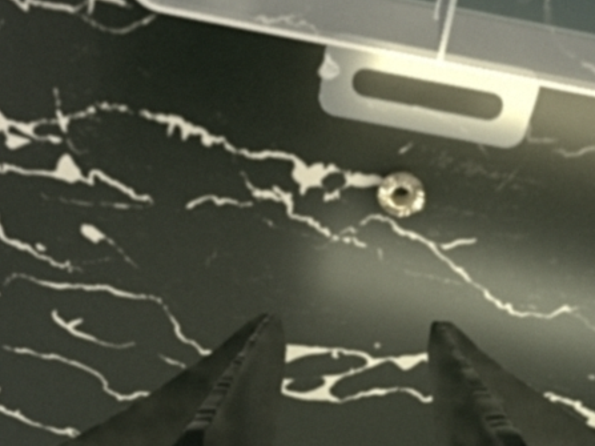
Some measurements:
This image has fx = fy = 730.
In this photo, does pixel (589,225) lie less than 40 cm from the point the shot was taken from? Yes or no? Yes
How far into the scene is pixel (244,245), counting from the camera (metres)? 0.228
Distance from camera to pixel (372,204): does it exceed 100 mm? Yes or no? Yes
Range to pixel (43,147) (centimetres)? 22.2
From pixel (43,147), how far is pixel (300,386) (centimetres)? 11.2
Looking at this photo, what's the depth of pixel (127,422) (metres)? 0.089
